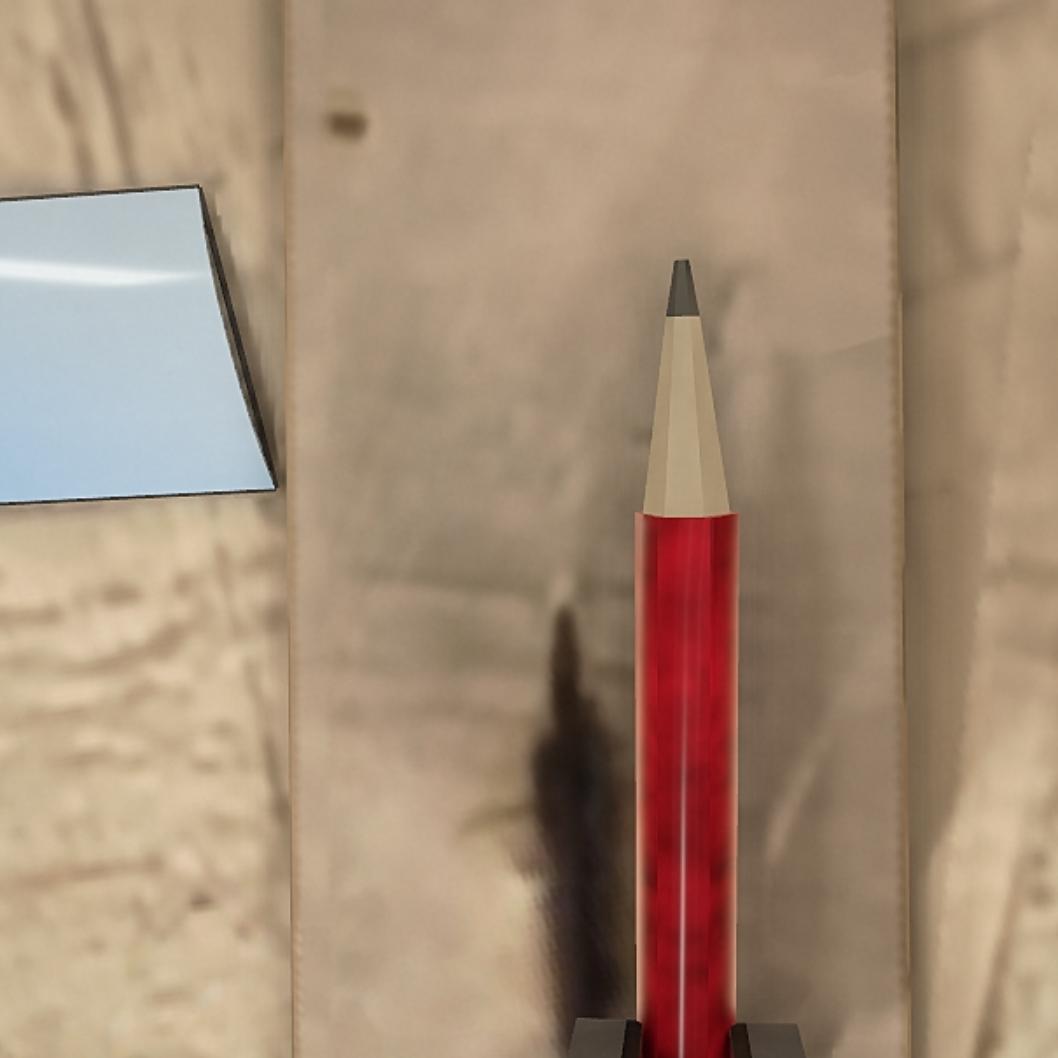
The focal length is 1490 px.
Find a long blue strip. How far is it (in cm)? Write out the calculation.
Pixel: (13, 397)
Edges: (80, 192), (96, 501)
Apparent size = sqrt((96 - 80)^2 + (501 - 192)^2) = 309 px
True size: about 3.7 cm
Distance = focal length * true size / apparent size = 1490 * 3.7 / 309 = 17.8 cm
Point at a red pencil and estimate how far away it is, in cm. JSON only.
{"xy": [681, 901], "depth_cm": 14.1}
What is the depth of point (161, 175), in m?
0.176
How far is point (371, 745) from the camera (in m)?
0.165
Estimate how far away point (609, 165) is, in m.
0.154
